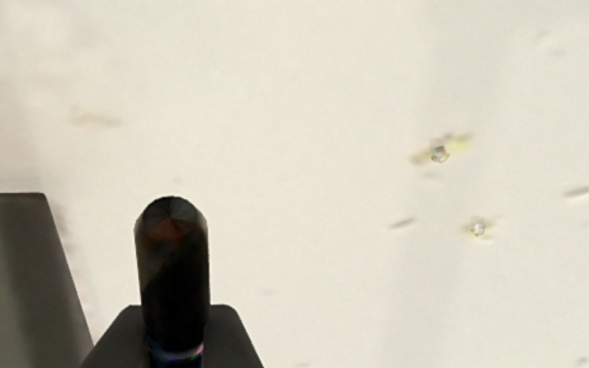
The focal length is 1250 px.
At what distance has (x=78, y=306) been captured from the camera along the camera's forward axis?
204mm

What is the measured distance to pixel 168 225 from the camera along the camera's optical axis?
12.5 cm

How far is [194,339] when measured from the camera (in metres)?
0.14

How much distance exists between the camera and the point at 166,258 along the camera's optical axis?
0.410 ft

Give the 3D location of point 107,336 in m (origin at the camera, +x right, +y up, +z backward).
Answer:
(-0.020, -0.016, -0.133)

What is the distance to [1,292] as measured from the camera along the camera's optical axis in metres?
0.20

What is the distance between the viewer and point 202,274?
13.0 centimetres

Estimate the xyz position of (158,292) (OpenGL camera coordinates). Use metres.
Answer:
(-0.014, -0.011, -0.130)

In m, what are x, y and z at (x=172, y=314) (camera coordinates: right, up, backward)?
(-0.013, -0.014, -0.132)

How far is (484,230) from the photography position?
0.636 ft

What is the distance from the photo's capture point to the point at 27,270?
0.645 feet

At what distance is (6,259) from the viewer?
0.19m
